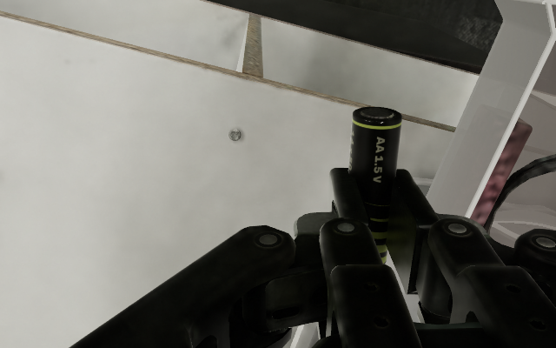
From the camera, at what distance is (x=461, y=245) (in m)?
0.118

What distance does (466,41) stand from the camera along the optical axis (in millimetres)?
1126

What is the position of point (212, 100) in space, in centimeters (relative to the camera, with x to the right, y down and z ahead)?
(-3.7, -4.1, 29.8)

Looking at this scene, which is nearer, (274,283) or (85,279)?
(274,283)

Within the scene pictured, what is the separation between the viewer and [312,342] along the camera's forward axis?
358 mm

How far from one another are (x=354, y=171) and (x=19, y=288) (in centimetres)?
27.5

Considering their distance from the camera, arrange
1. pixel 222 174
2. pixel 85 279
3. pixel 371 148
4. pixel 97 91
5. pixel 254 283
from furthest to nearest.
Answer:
1. pixel 85 279
2. pixel 222 174
3. pixel 97 91
4. pixel 371 148
5. pixel 254 283

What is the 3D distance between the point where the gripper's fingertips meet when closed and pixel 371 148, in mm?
25

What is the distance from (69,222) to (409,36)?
0.609 meters

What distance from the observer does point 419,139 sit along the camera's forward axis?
1.020ft

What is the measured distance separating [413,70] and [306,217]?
0.498m

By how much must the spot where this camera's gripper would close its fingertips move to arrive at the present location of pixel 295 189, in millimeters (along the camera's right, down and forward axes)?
(-17, 2, 151)

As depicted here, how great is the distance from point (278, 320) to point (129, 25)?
514 mm

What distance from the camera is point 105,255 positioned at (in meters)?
0.335

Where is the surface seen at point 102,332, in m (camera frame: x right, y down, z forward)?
(-0.029, 0.027, 0.089)

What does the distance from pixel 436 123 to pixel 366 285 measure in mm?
238

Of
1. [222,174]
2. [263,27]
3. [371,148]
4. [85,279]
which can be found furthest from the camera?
[263,27]

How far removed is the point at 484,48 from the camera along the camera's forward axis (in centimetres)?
113.3

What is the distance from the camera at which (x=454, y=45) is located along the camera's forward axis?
78.9 cm

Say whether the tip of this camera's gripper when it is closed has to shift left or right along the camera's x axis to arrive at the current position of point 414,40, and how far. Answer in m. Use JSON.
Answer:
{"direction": "right", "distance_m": 0.164}

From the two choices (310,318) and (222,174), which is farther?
(222,174)

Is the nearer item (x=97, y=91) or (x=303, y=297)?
(x=303, y=297)

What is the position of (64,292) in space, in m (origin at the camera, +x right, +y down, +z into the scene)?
(-0.138, 0.076, 0.345)

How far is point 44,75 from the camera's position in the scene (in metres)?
0.290

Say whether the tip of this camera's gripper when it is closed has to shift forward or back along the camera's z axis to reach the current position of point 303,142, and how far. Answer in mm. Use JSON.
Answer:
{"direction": "forward", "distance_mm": 139}

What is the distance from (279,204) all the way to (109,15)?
0.353 metres

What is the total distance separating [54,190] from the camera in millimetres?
317
